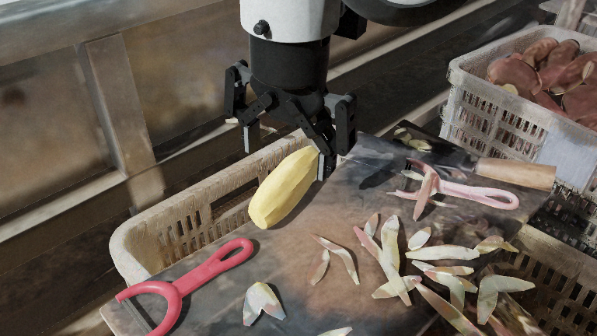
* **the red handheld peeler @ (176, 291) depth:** 438mm
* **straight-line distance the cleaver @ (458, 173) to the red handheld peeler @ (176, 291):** 360mm
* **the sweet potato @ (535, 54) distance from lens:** 914mm
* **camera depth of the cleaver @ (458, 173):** 579mm
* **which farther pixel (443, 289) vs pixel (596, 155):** Pixel (596, 155)
